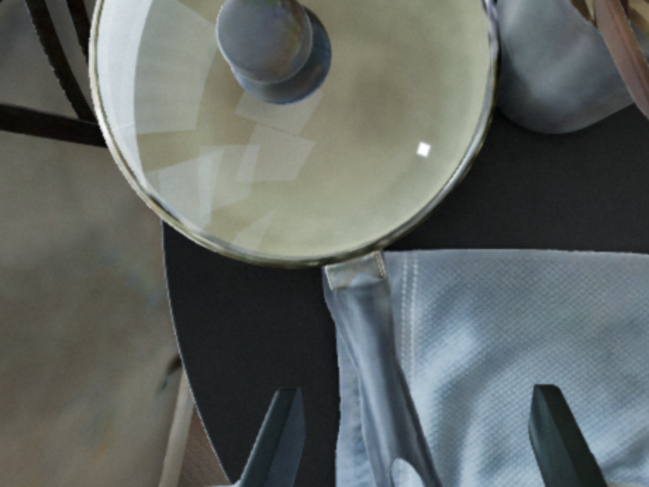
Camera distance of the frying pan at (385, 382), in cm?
24.4 cm
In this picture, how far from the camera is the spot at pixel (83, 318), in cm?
78.1 cm
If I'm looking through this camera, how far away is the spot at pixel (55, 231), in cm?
68.0 cm
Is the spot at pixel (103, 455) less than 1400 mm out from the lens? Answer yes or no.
yes
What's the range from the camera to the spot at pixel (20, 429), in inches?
28.7 in
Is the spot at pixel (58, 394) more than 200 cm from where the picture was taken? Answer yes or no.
no
